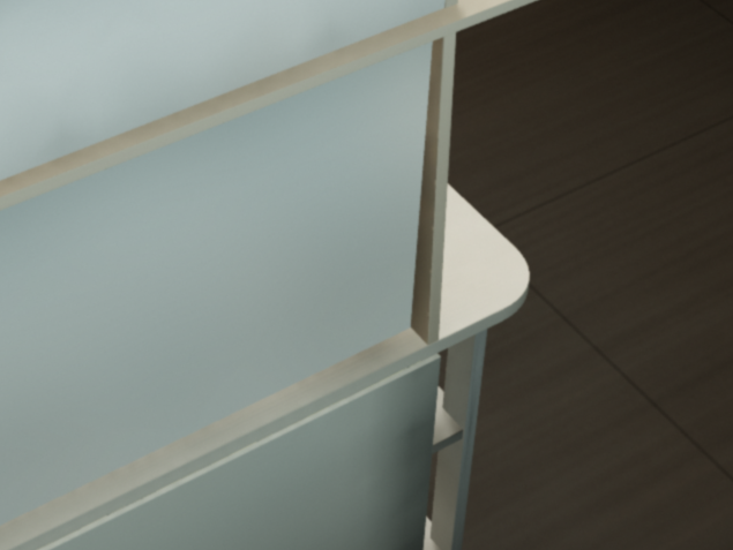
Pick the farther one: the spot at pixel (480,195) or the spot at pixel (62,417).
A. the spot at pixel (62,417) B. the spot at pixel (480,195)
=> B
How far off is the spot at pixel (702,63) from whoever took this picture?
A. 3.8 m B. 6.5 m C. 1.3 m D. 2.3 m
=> D
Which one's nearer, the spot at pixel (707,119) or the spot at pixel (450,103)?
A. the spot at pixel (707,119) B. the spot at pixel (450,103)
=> B
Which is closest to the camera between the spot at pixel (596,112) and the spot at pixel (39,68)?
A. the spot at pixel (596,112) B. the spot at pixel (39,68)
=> B
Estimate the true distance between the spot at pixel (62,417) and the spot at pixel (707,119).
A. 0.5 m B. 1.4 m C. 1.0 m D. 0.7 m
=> B
